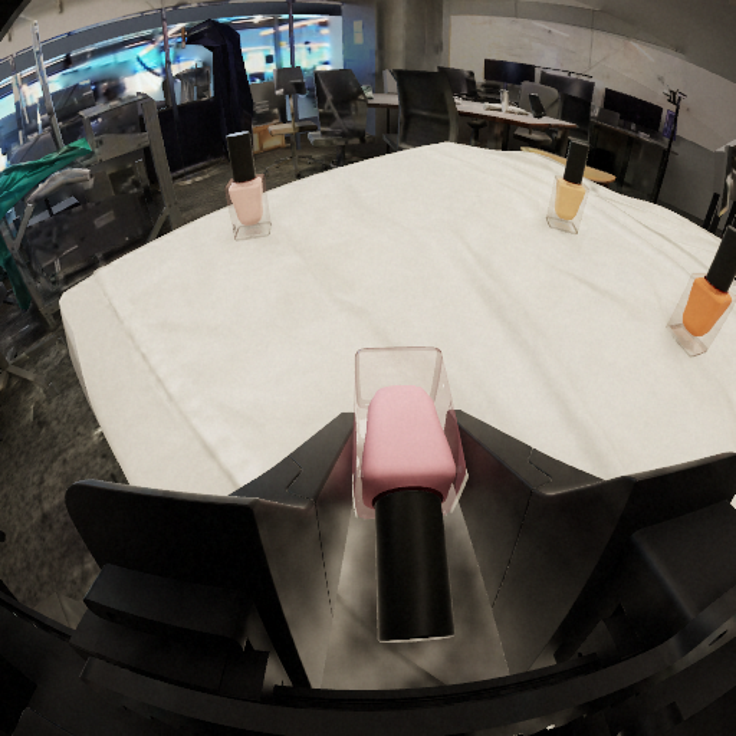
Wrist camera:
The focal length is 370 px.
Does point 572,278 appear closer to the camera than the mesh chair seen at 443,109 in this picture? Yep
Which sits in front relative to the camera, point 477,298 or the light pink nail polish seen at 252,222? Point 477,298 is closer to the camera.
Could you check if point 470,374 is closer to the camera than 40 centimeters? Yep
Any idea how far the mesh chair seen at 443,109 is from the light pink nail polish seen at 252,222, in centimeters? 183.8 centimeters or so.
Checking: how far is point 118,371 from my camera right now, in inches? I'd estimate 6.2 inches.
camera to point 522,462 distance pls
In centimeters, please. Estimated at 6.6 centimeters.
